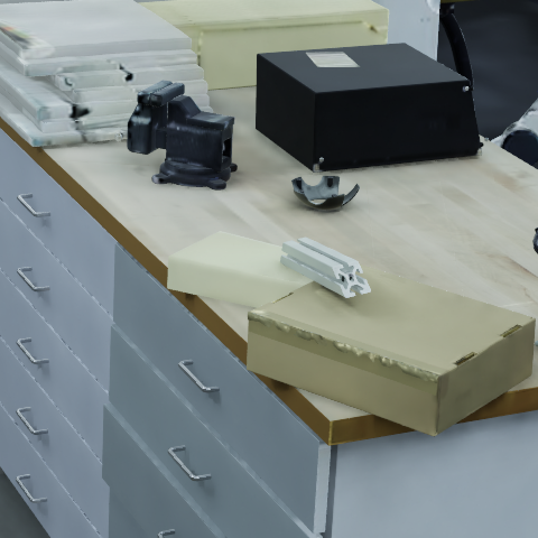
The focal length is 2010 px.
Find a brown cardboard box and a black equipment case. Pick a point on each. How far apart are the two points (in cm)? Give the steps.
Brown cardboard box: pixel (425, 346), depth ≈ 263.3 cm
Black equipment case: pixel (400, 83), depth ≈ 354.3 cm
Offset in the image plane ≈ 43.1 cm
Depth offset = 354.3 − 263.3 = 91.0 cm
Total distance = √(offset in the image plane² + depth offset²) = √(43.1² + 91.0²) = 100.7 cm
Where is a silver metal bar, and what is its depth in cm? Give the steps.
Pixel: (333, 268)
Edges: (318, 283), (335, 251)
Span in pixels = √((335 − 318)² + (283 − 251)²) = 36 px
Physical span ≈ 5.1 cm
Distance from the camera = focal length × physical span ÷ span in pixels = 2010 × 5.1 ÷ 36 = 284.8 cm
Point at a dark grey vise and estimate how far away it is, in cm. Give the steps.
Pixel: (200, 137)
Edges: (133, 111), (230, 173)
Span in pixels = √((230 − 133)² + (173 − 111)²) = 115 px
Physical span ≈ 19.6 cm
Distance from the camera = focal length × physical span ÷ span in pixels = 2010 × 19.6 ÷ 115 = 342.6 cm
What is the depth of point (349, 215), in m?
3.328
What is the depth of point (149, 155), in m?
3.542
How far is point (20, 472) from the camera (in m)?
3.903
